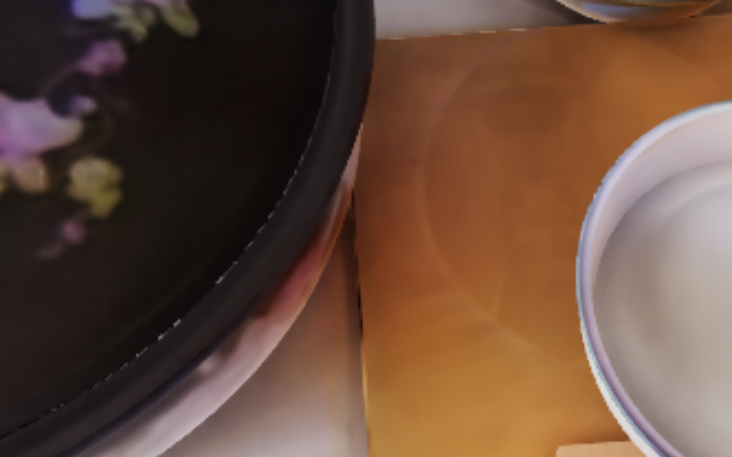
Input: The spot at (730,20) or the spot at (579,269): which one is nearer the camera?
Output: The spot at (579,269).
Input: Camera-wise, the spot at (634,216) or the spot at (238,233), which is closer?
Output: The spot at (238,233).
Input: Give me the depth of the black floral pot @ (174,376). (Unit: millimeters)
Output: Roughly 254 mm.
Input: Estimate the camera's range to the spot at (359,436). (Unit: millimeters)
Output: Roughly 359 mm.
Input: What distance is there between the spot at (638,403) and the spot at (730,20), in millimeters?
Output: Roughly 189 mm.
Input: How far is it from the spot at (359,436) over to the spot at (634,216), in millimeters?
Output: Roughly 126 mm.
Input: Give the 3D distance separating the black floral pot @ (174,376) and the spot at (579,269). (Unit: millimeters)
Output: Roughly 112 mm.
Input: The spot at (238,233) is how far from the spot at (392,172), in millimeters?
Output: Roughly 113 mm.
